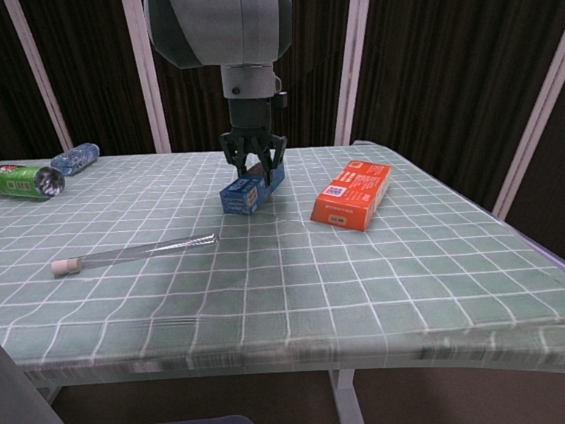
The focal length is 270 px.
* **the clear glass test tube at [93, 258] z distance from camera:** 35.8 cm
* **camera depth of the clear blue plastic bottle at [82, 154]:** 73.3 cm
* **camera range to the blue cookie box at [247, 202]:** 47.5 cm
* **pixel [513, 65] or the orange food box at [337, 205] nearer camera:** the orange food box at [337, 205]
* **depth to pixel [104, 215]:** 50.2 cm
